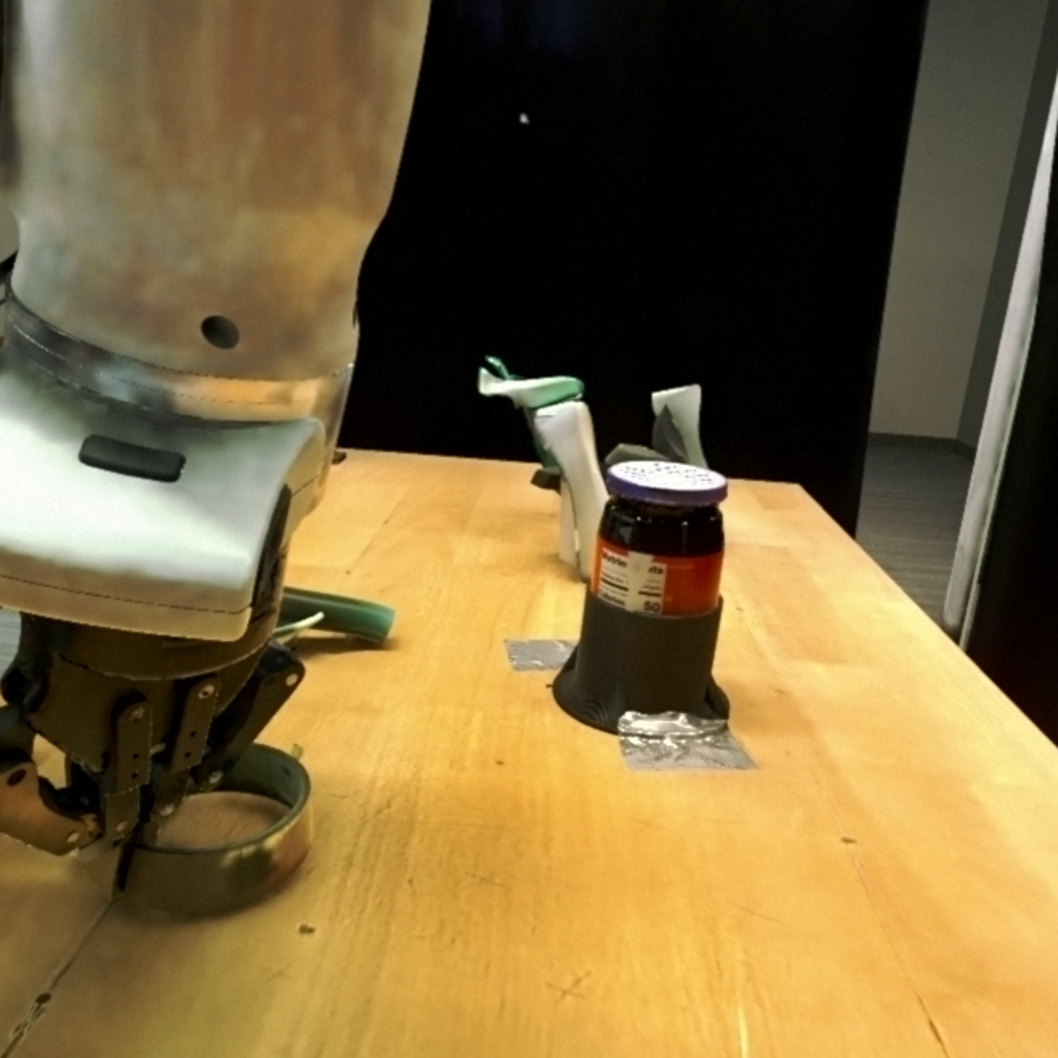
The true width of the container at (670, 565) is 7 cm.
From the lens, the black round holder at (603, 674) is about 51 cm away.
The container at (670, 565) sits 49 cm from the camera.
